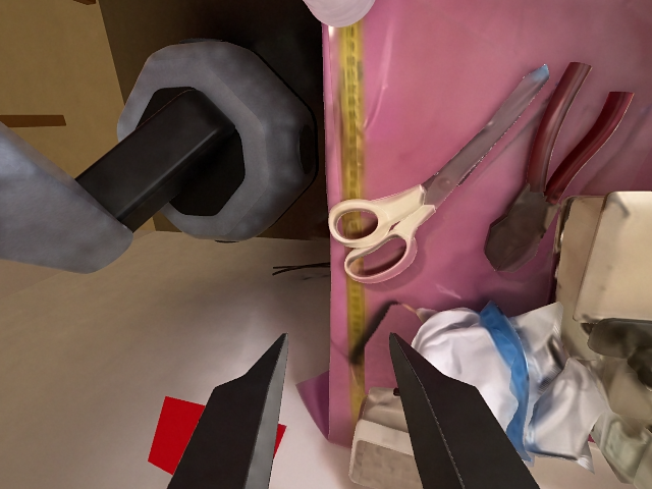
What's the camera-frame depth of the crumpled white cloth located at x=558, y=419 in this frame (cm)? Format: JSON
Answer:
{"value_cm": 22.1}
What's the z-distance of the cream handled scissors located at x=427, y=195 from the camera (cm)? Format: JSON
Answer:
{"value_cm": 27.3}
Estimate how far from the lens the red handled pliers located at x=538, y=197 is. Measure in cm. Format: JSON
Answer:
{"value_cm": 24.8}
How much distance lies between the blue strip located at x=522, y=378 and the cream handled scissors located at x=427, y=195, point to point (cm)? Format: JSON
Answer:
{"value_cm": 15.7}
